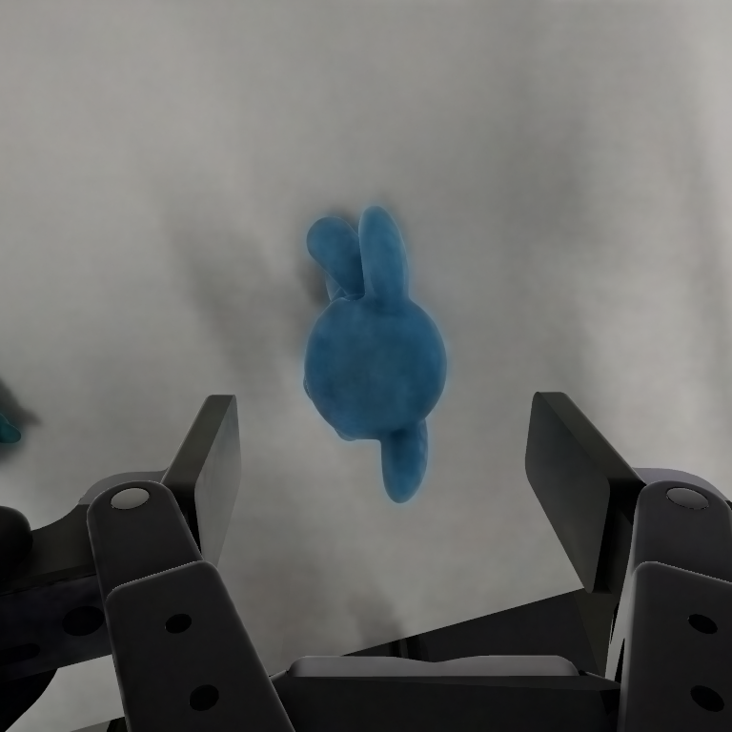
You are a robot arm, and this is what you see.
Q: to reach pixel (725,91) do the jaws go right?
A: Yep
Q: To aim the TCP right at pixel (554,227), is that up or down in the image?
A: Up
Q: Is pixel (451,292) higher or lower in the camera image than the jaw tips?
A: Higher
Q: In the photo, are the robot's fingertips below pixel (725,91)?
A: Yep
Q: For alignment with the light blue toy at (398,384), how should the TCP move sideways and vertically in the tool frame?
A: 4 millimetres right, then 6 millimetres up
